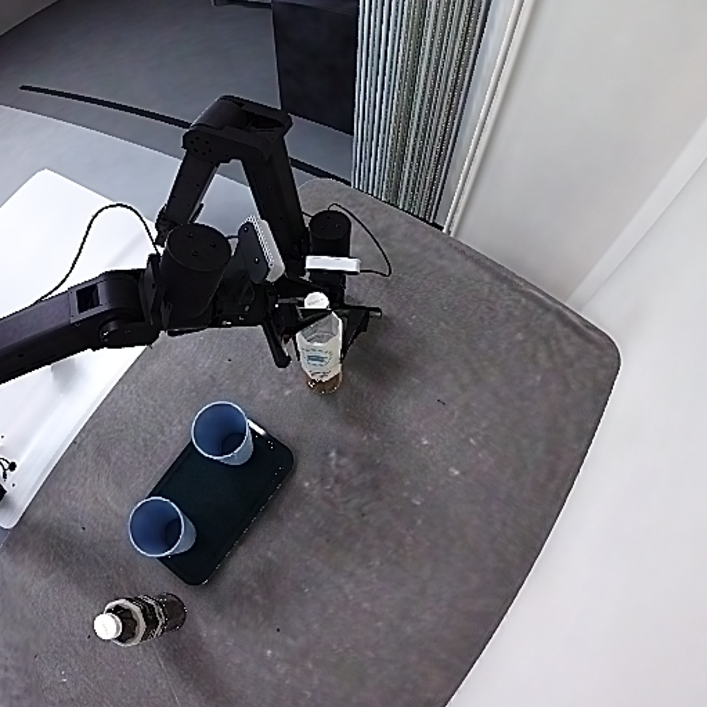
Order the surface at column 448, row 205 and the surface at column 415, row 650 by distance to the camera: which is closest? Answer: The surface at column 415, row 650.
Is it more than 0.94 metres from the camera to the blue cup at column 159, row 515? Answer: No.
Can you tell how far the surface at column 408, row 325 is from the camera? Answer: 0.810 metres.
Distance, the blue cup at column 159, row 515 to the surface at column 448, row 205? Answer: 1.632 metres.
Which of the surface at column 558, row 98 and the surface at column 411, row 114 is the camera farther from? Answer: The surface at column 411, row 114.
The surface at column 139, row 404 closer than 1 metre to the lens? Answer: Yes.
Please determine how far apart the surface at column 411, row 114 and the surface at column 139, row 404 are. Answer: 1.362 metres.
